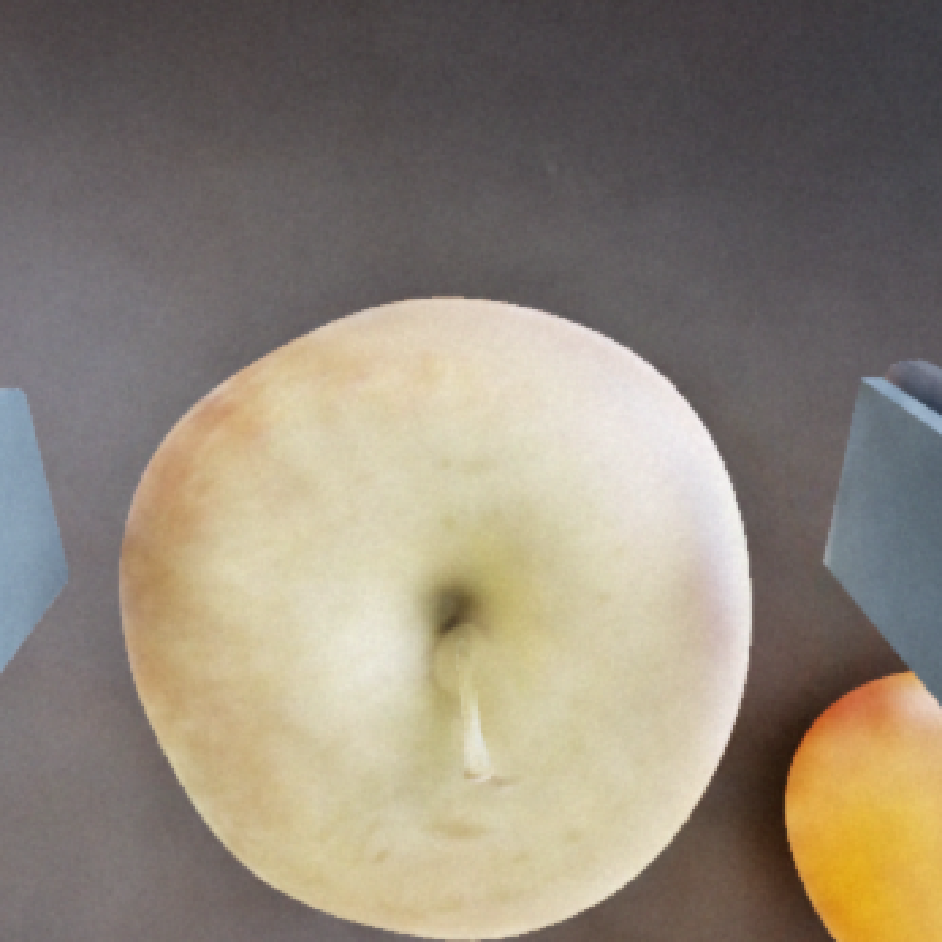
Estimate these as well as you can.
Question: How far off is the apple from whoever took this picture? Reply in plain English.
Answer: 80 mm or so.

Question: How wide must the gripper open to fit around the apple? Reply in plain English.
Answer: 67 mm or so.

